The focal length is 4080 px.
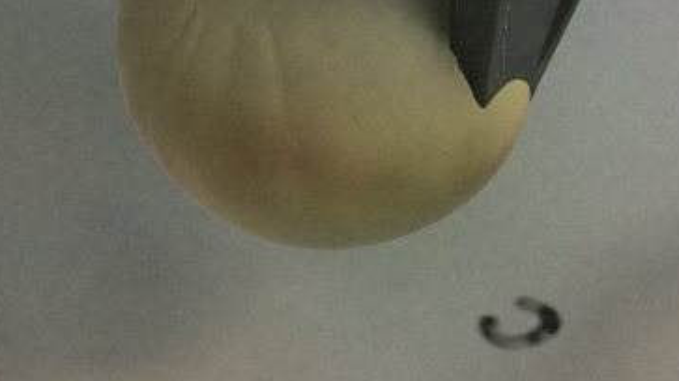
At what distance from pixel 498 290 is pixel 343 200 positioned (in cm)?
8.7

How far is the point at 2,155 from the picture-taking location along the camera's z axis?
592 millimetres

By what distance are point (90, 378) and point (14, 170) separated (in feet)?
0.15

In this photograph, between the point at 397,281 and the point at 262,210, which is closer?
the point at 262,210

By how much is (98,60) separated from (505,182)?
0.07 m

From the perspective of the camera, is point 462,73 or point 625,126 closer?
point 462,73

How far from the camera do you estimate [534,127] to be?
0.60 metres

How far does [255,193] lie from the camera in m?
0.49

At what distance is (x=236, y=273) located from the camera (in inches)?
22.64

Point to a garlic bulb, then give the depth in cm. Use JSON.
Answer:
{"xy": [275, 34], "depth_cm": 48.5}

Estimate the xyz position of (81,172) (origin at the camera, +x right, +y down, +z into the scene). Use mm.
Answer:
(-37, -3, 590)

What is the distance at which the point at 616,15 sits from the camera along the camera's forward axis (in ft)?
2.04

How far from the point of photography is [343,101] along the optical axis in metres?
0.48

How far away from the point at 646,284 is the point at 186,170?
0.332 feet

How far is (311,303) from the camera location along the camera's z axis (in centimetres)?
57.1

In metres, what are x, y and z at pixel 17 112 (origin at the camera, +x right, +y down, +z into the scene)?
(-0.047, -0.011, 0.600)

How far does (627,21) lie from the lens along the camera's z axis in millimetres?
620

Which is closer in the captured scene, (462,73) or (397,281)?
(462,73)
